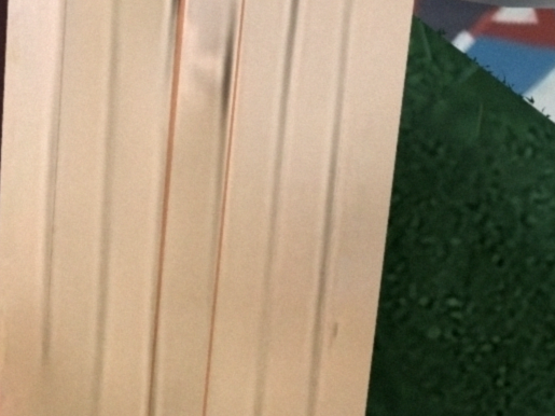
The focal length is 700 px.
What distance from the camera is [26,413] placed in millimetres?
120

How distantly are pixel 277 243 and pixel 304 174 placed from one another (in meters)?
0.013

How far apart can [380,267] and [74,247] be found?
0.052 m

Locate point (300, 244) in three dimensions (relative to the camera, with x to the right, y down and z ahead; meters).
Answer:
(0.004, 0.006, 0.119)

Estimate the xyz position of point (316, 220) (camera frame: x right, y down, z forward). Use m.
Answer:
(0.006, 0.002, 0.118)

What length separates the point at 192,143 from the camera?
0.115 metres

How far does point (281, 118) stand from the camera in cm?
11.5

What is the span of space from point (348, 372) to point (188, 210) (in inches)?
1.57

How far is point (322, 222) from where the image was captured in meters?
0.119

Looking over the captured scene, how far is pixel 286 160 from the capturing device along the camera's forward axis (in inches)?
4.58

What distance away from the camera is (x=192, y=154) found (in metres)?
0.115

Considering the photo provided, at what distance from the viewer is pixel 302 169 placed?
0.117m

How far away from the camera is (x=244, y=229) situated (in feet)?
0.386

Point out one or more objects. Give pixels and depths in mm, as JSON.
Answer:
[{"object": "stick-covered red box", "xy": [271, 85], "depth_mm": 114}]
